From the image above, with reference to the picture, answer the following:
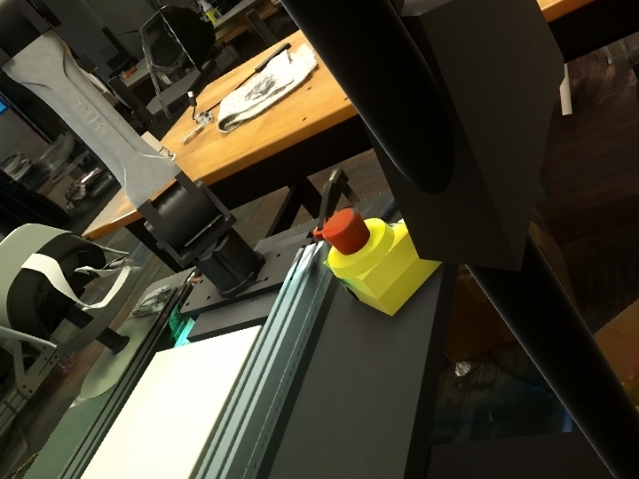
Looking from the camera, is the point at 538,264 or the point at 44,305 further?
the point at 44,305

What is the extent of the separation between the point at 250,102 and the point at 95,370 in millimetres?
541

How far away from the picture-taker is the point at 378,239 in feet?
1.923

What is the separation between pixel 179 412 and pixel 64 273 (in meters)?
0.346

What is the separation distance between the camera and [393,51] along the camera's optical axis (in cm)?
23.6

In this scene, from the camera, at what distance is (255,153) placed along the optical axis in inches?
39.26

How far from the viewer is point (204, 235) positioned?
76.1 centimetres

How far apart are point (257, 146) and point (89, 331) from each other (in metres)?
0.378

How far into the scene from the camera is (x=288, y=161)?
1.060m

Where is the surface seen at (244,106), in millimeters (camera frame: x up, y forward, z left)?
(246, 1184, 137)

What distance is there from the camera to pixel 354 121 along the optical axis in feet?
3.180

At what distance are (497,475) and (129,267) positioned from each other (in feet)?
1.919

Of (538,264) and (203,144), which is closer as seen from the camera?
(538,264)

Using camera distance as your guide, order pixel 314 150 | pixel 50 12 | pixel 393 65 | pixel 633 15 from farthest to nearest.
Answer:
pixel 314 150 > pixel 633 15 > pixel 50 12 > pixel 393 65

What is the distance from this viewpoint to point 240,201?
3.787ft

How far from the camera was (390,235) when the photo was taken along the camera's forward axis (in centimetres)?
59.4

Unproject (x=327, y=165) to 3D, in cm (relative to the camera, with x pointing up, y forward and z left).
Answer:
(12.1, 104.2, -1.3)
